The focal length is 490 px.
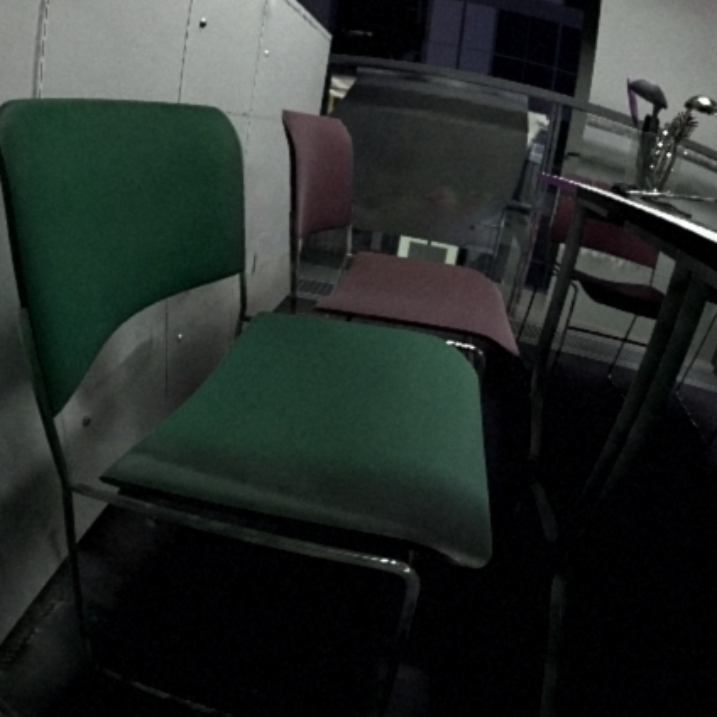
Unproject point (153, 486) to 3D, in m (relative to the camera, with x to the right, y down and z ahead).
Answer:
(-0.177, 0.110, 0.390)

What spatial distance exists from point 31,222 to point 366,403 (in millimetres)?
409

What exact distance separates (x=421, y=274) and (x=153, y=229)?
0.69 meters

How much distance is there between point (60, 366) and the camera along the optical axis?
36.4 cm

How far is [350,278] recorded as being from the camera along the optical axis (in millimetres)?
1070

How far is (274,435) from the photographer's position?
0.50m

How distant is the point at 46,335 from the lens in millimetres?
341

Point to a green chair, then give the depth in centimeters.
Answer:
[296,398], 58.6 centimeters

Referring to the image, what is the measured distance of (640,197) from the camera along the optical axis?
873 mm

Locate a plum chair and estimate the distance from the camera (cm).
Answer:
[328, 203], 107.0 cm

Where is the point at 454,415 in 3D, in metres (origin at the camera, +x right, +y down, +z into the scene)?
(0.118, 0.068, 0.594)

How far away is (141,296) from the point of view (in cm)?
56.7

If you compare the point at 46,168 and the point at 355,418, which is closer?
the point at 46,168

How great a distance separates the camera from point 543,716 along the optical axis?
52.3 cm

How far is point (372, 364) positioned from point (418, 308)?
260mm

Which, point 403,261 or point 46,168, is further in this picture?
point 403,261

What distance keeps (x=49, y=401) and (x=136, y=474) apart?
0.338 ft

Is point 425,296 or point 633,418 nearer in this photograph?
point 633,418

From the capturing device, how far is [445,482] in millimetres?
462
